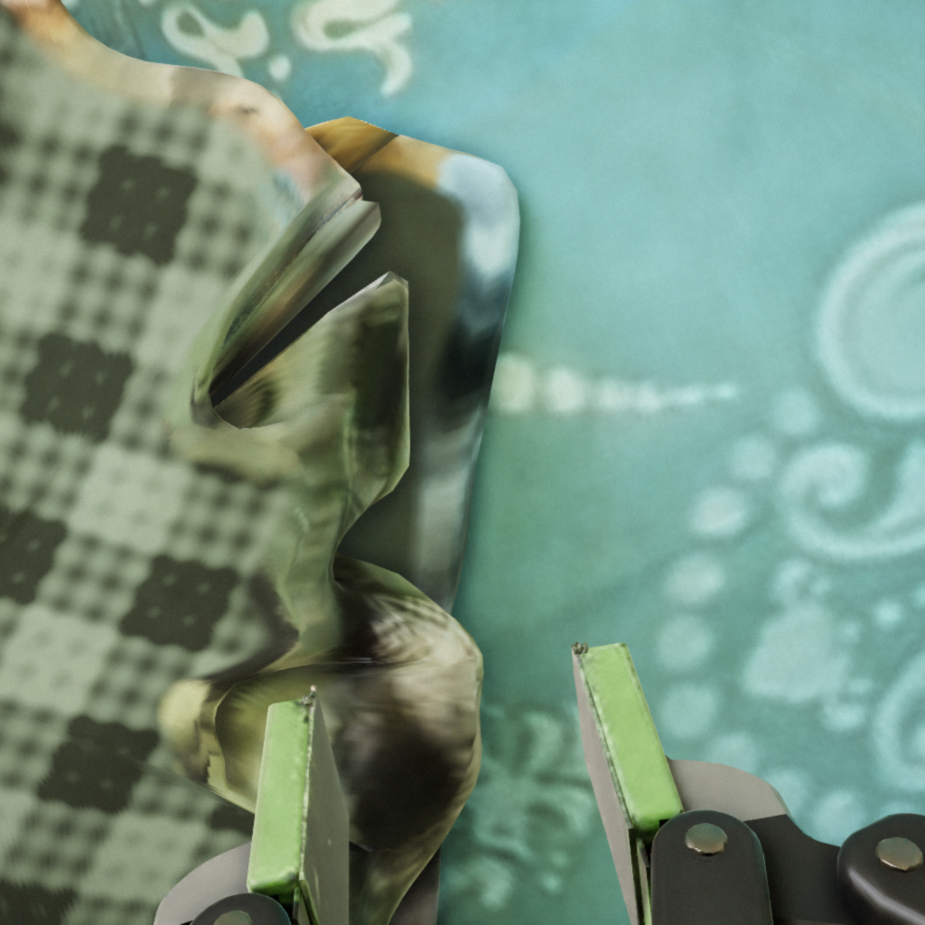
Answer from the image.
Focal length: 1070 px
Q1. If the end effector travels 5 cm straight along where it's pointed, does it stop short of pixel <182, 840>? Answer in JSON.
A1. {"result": true}

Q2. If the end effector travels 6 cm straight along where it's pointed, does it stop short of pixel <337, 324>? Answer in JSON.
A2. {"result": true}

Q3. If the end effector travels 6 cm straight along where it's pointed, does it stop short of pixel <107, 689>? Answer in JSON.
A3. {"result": true}

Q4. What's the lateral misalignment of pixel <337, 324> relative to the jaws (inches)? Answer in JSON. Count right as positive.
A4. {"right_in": -0.7}

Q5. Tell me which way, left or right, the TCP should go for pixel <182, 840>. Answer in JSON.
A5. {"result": "left"}

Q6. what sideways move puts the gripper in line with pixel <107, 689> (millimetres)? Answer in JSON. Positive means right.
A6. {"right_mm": -76}

